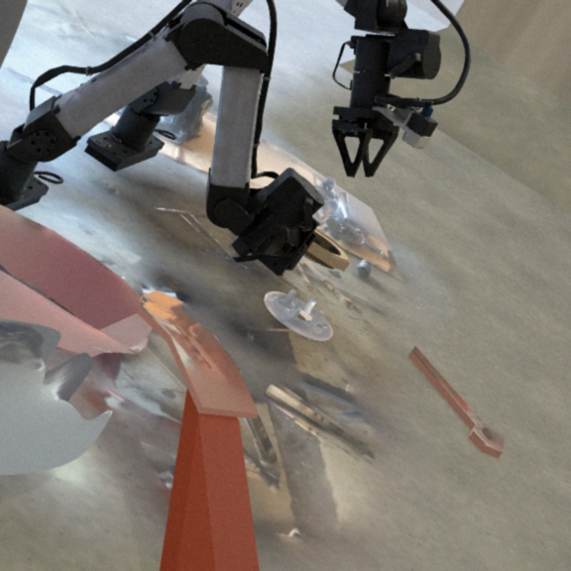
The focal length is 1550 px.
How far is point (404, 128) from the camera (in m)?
2.294
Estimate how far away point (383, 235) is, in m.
2.969
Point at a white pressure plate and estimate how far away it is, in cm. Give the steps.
Pixel: (323, 328)
Endpoints: (265, 295), (331, 328)
Apparent span = √((331 − 265)² + (328 − 295)²) = 74 px
Actual span ≈ 11.9 cm
Depth = focal length × actual span ÷ apparent span = 1550 × 11.9 ÷ 74 = 249.3 cm
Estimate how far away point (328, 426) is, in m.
2.114
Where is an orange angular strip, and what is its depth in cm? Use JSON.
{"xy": [212, 464], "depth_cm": 172.9}
